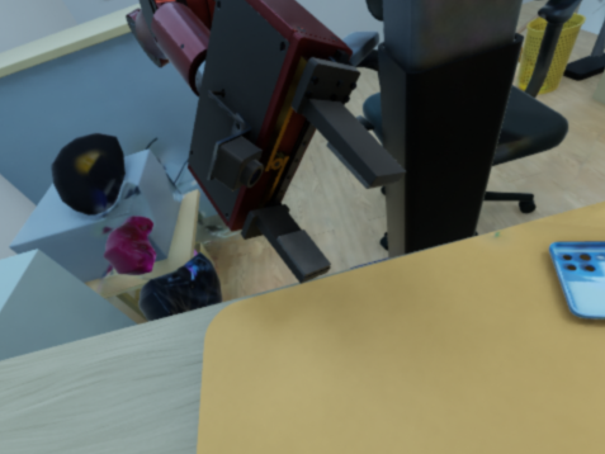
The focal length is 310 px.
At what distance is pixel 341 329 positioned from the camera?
0.265 metres

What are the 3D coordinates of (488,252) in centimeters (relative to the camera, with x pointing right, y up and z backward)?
(17.0, -2.6, -28.7)

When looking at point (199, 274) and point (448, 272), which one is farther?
point (199, 274)

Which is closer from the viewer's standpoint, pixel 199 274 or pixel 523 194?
pixel 199 274

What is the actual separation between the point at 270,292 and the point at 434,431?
18.2 centimetres

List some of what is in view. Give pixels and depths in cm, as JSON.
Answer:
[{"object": "office chair", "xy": [523, 109], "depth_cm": 93.0}]

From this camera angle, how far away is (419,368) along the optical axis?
227 millimetres

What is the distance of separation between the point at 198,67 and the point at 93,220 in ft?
2.658

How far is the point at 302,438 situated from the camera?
21.1 cm

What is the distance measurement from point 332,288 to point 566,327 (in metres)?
0.181

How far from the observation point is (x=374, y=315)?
268 millimetres

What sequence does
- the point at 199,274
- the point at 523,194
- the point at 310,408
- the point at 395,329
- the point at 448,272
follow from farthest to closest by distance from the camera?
the point at 523,194 → the point at 199,274 → the point at 448,272 → the point at 395,329 → the point at 310,408

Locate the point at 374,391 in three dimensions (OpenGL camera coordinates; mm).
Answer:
(54, -125, -223)

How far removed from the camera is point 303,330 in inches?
10.75

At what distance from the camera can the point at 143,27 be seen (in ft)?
1.395

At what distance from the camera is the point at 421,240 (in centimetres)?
70.1

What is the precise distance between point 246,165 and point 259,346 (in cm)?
16.5

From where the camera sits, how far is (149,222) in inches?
33.11
